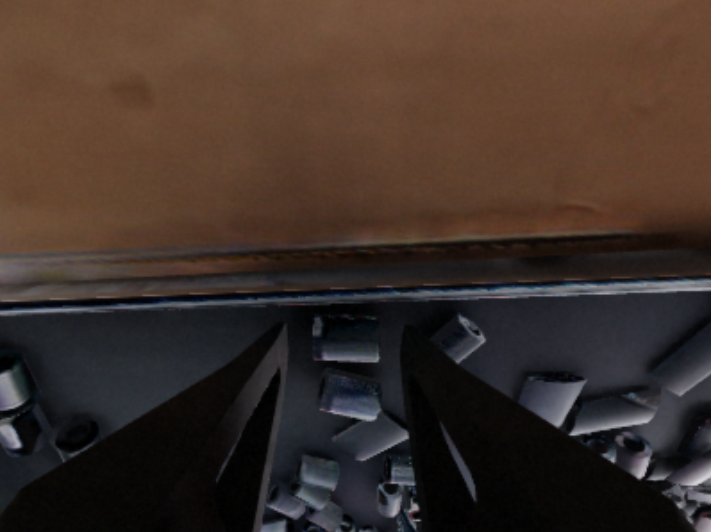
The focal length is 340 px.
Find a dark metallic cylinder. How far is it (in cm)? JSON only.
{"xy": [329, 336], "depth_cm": 11.1}
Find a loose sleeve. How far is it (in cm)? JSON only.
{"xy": [647, 406], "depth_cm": 14.0}
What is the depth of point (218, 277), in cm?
11.5
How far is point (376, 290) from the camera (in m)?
0.088
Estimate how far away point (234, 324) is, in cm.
12.7
